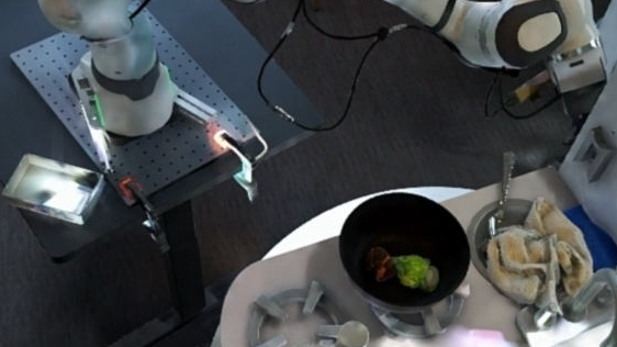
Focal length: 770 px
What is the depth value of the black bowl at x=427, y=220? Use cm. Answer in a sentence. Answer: The black bowl at x=427, y=220 sits about 103.7 centimetres away.
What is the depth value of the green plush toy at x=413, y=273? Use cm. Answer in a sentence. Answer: The green plush toy at x=413, y=273 sits about 99.1 centimetres away.
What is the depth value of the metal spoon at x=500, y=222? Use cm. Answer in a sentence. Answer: The metal spoon at x=500, y=222 sits about 112.0 centimetres away.
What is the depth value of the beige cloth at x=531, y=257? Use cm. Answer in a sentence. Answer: The beige cloth at x=531, y=257 sits about 103.3 centimetres away.
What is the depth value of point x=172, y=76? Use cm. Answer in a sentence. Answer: Point x=172, y=76 sits about 163.2 centimetres away.
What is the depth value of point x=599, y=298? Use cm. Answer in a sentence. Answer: Point x=599, y=298 sits about 100.9 centimetres away.
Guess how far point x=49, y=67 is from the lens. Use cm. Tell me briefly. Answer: 162.4 centimetres from the camera.
